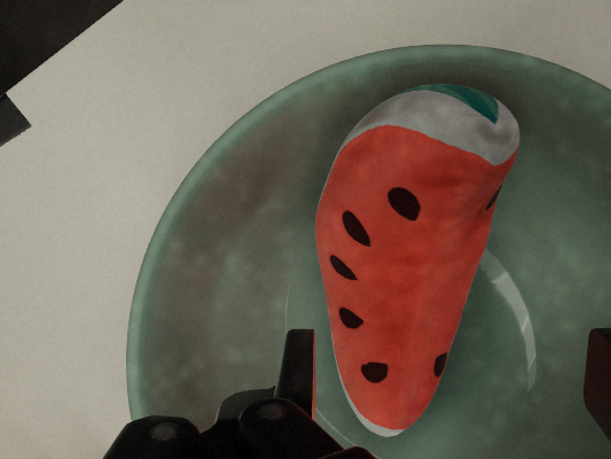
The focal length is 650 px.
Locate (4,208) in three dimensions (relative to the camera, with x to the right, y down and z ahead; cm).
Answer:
(-12.3, -0.9, 27.0)

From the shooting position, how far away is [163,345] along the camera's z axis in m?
0.184

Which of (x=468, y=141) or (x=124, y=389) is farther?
(x=124, y=389)

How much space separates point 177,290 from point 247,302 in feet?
0.137

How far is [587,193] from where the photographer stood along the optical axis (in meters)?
0.198

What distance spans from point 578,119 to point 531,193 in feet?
0.145

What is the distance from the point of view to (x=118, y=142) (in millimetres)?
267

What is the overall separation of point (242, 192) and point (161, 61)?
0.102m

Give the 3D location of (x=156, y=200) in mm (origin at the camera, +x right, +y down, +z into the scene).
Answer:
(-60, -12, 265)

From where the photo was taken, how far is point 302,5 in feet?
0.862

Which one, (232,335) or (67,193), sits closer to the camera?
(232,335)

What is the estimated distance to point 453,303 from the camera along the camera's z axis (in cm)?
20.2

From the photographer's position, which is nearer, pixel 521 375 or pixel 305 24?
pixel 521 375

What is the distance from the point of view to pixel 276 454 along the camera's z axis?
0.343 ft

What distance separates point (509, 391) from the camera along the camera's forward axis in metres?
0.237

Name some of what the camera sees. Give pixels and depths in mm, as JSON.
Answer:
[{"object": "watermelon slice toy", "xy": [422, 200], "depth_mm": 162}]

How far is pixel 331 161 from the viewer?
212mm
